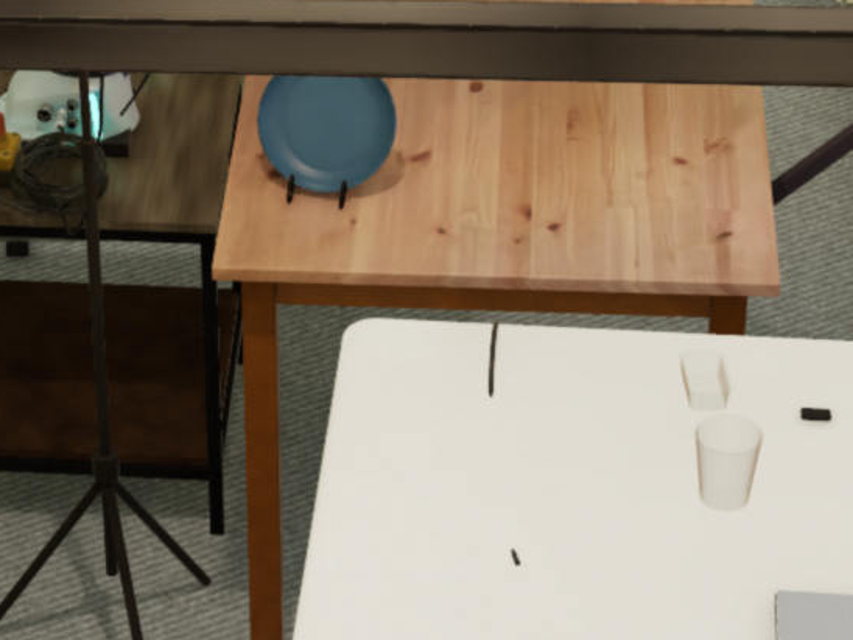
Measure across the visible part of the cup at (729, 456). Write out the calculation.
Actual size ≈ 11.4 cm
Edge pixels: (729, 414), (729, 512)
Size in pixels = 512 - 414 = 98 px
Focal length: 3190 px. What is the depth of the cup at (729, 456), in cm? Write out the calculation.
Depth = focal length × actual size / size in pixels = 3190 × 11.4 / 98 = 371.1 cm
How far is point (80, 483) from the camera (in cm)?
509.9
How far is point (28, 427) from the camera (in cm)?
497.9
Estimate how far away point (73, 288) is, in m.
5.297
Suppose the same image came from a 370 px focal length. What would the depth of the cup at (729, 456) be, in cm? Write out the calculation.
Depth = focal length × actual size / size in pixels = 370 × 11.4 / 98 = 43.0 cm
